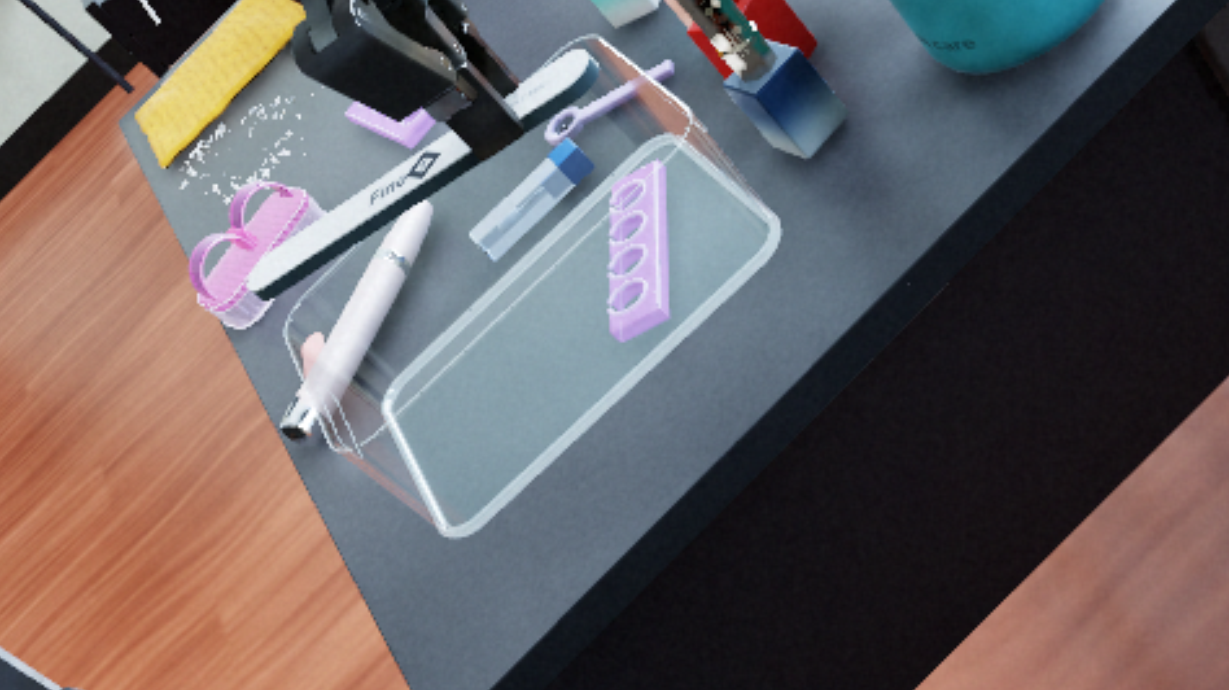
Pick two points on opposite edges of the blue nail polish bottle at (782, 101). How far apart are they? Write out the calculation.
Physical span ≈ 3.4 cm
Edges: (754, 126), (818, 72)
Span in pixels = √((818 − 754)² + (126 − 72)²) = 84 px
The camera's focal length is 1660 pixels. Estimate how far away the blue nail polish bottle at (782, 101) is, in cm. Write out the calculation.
Depth = focal length × physical span / span in pixels = 1660 × 3.4 / 84 = 67.2 cm
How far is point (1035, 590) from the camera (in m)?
1.372
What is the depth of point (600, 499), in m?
0.605
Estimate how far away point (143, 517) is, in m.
2.507
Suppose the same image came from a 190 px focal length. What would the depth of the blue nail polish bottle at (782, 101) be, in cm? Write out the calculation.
Depth = focal length × physical span / span in pixels = 190 × 3.4 / 84 = 7.7 cm
